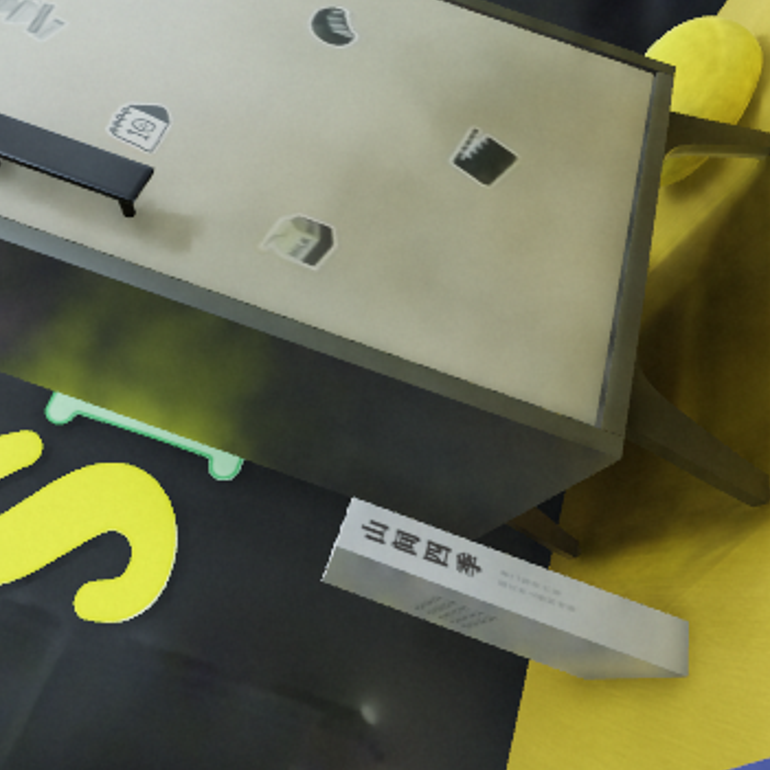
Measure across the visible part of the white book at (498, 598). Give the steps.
Physical size ≈ 26.0 cm
Endpoints: (337, 539), (688, 669)
Size in pixels = √((688 - 337)² + (669 - 539)²) = 374 px
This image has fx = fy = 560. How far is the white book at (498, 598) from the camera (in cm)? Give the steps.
Distance = focal length · physical size / size in pixels = 560 · 26.0 / 374 = 38.9 cm
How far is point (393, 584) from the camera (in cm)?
43.3
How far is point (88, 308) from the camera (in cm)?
39.5
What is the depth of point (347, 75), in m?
0.444
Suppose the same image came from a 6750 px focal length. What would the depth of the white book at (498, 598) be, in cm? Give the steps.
Distance = focal length · physical size / size in pixels = 6750 · 26.0 / 374 = 469.3 cm
